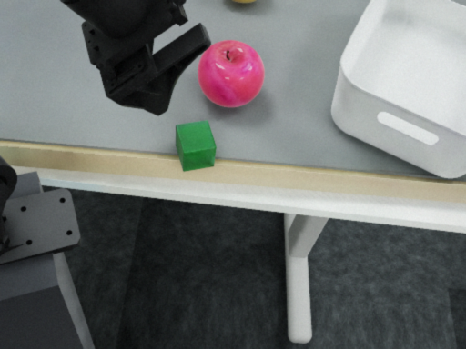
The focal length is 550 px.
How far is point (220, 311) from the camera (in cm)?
135.6
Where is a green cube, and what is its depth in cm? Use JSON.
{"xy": [196, 136], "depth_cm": 61.2}
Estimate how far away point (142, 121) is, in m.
0.665
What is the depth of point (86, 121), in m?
0.655
